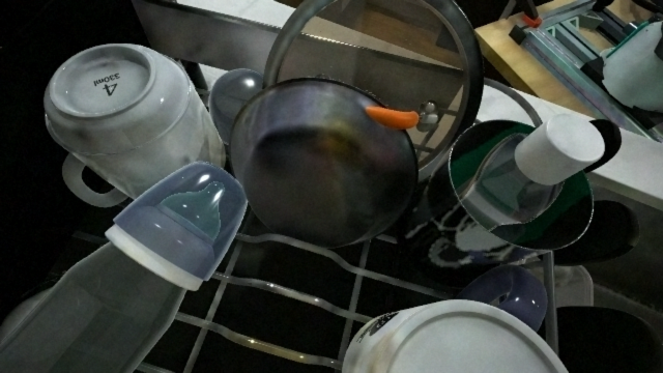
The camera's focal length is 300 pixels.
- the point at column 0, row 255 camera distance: 0.174 m
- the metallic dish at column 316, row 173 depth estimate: 0.173 m
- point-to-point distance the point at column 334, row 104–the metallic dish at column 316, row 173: 0.040 m
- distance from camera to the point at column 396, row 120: 0.173 m
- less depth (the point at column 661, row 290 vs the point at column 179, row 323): The point at column 179, row 323
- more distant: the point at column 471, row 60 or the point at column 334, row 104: The point at column 471, row 60
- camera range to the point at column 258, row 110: 0.182 m
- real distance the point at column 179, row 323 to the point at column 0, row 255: 0.122 m
